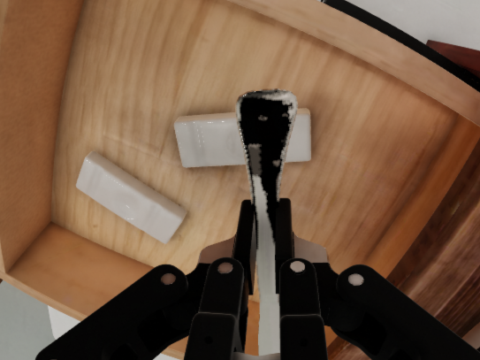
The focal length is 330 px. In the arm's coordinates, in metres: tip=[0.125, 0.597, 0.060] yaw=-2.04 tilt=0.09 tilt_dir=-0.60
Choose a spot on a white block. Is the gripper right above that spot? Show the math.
White block: at (137, 197)
Where the gripper would land: (270, 140)
Error right in the image ≈ -0.110 m
Error up in the image ≈ -0.047 m
Image right, in the arm's axes = (cos(yaw), sin(yaw)) = (cos(-2.04), sin(-2.04)) = (-0.452, -0.892)
Image up, in the arm's axes = (-sin(yaw), cos(yaw)) = (0.892, -0.452)
Move = error right × image right + error up × image up = -0.110 × (-0.452, -0.892) + (-0.047) × (0.892, -0.452) = (0.008, 0.119) m
New position = tip + move = (0.125, 0.597) + (0.008, 0.119) = (0.133, 0.716) m
Length of the move = √(0.008² + 0.119²) = 0.119 m
Lined up (within 0.02 m)? 0.119 ≥ 0.02, so no
